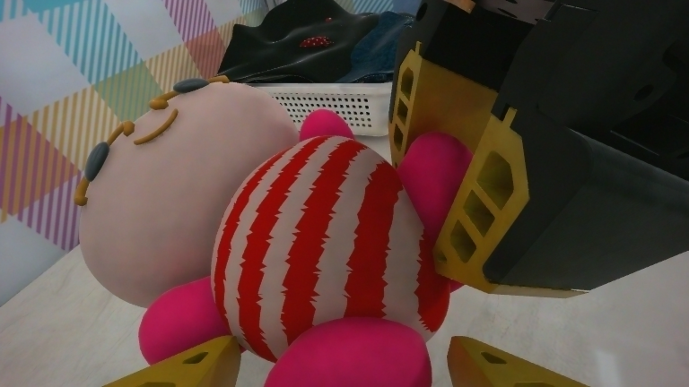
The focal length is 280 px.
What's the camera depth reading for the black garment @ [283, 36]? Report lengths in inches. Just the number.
19.8
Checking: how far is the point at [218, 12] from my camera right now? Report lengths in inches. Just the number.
21.7
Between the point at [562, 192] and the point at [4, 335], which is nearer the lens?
point at [562, 192]
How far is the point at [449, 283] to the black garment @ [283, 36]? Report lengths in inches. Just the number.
20.9
